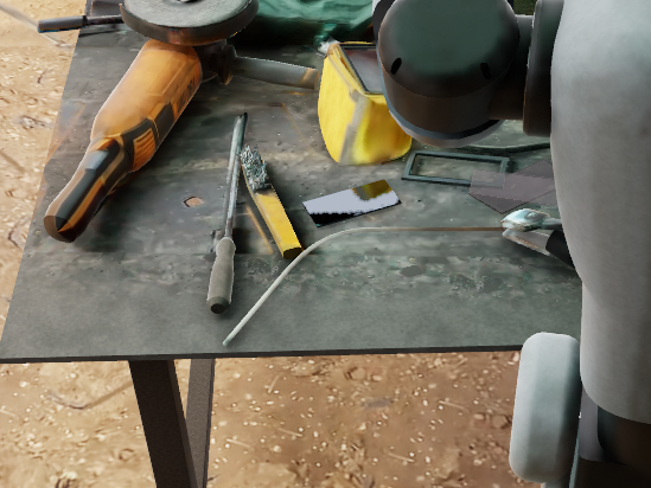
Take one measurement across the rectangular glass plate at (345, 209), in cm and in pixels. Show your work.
Actual size ≈ 11.0 cm
Edges: (309, 215), (393, 191)
Apparent size = √((393 − 309)² + (215 − 191)²) = 87 px
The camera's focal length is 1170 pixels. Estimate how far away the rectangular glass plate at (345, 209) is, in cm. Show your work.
Distance from the camera = focal length × actual size ÷ apparent size = 1170 × 11.0 ÷ 87 = 147.9 cm
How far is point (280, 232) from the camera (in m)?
1.39
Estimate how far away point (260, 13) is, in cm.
170.0
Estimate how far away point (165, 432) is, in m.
1.56
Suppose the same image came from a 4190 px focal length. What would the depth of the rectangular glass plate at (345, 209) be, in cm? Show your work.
Distance from the camera = focal length × actual size ÷ apparent size = 4190 × 11.0 ÷ 87 = 529.8 cm
